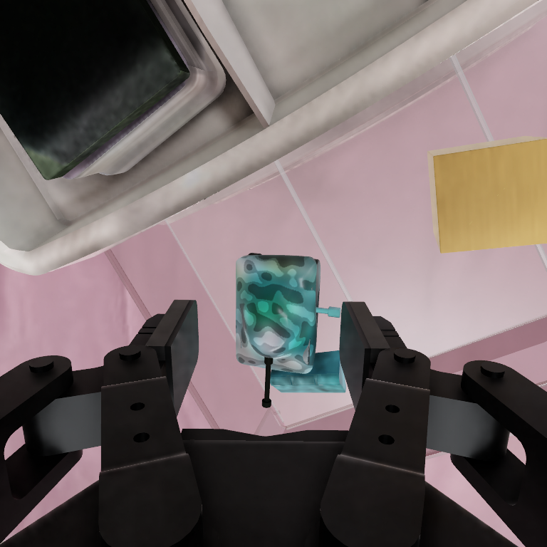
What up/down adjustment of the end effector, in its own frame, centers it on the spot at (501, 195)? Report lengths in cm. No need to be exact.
It's 4 centimetres up in the gripper's frame.

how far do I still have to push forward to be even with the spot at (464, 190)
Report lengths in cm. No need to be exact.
1 centimetre.

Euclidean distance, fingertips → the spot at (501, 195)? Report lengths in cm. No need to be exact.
9 centimetres.

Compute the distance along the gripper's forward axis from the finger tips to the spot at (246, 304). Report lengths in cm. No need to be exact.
4 centimetres.

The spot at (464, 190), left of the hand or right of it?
Right.

